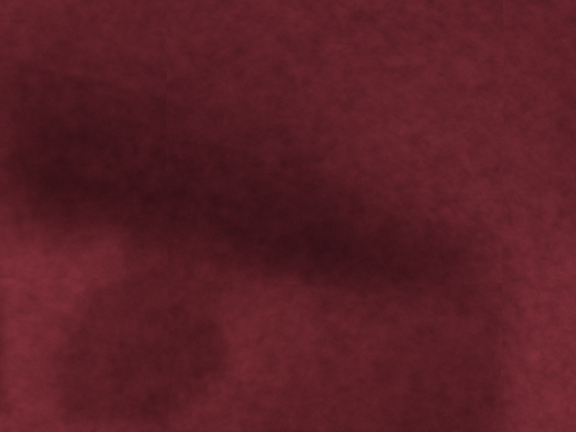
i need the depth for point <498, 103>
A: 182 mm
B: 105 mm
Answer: B
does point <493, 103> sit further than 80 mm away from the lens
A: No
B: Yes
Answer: B
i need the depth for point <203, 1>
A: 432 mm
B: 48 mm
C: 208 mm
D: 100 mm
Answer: D
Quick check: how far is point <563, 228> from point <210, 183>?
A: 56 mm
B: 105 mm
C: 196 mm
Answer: A
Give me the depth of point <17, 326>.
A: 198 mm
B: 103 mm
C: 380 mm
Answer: B
